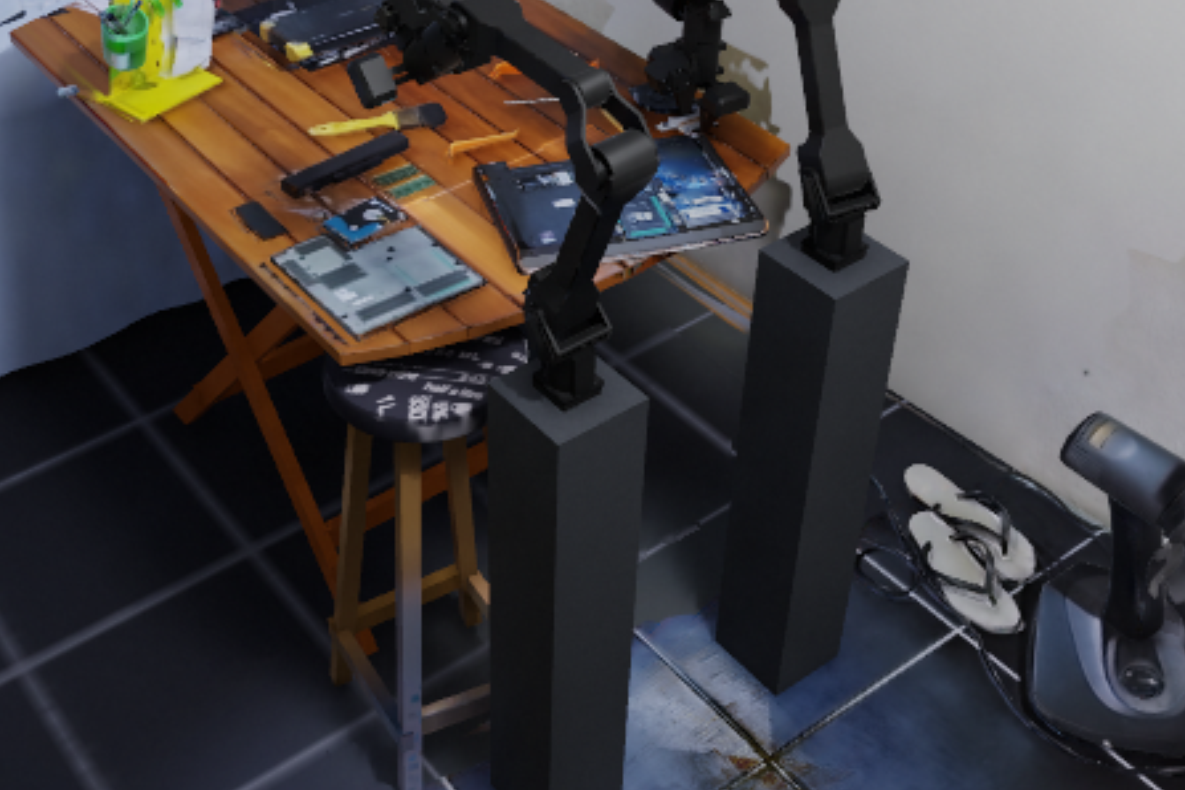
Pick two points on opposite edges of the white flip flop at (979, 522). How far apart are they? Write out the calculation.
True size ≈ 29.0 cm
Edge pixels: (914, 464), (1033, 571)
Size in the image = √((1033 - 914)² + (571 - 464)²) = 160 px
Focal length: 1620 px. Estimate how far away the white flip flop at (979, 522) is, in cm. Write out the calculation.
Distance = focal length × true size / size in the image = 1620 × 29.0 / 160 = 293.6 cm
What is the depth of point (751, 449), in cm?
237.9
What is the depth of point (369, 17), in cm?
265.6
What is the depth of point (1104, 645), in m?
2.555
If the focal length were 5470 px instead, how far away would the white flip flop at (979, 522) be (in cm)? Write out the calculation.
Distance = focal length × true size / size in the image = 5470 × 29.0 / 160 = 991.4 cm
